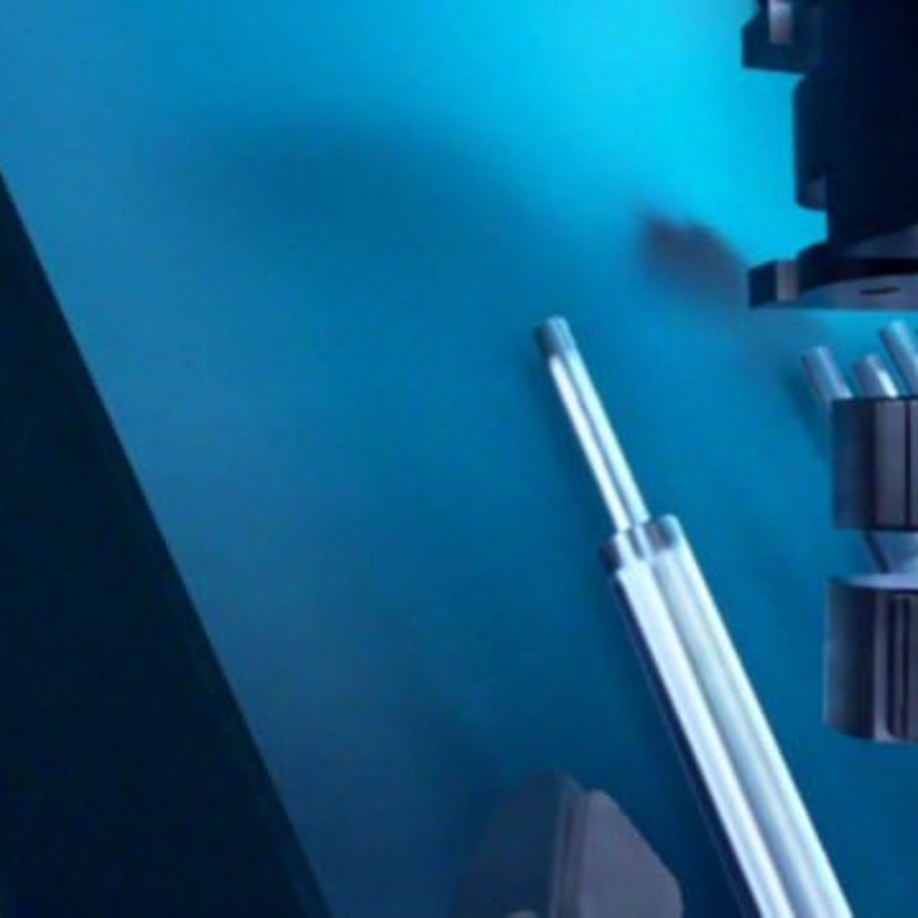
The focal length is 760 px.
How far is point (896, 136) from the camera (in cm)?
4.6
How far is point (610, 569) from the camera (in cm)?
13.1
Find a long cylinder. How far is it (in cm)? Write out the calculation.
Location: (710, 717)
Edge pixels: (635, 646), (716, 610)
Apparent size = √((716 − 635)² + (646 − 610)²) = 89 px
Actual size ≈ 1.5 cm
Distance from the camera = focal length × actual size ÷ apparent size = 760 × 1.5 ÷ 89 = 12.8 cm
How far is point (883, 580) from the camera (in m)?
0.120
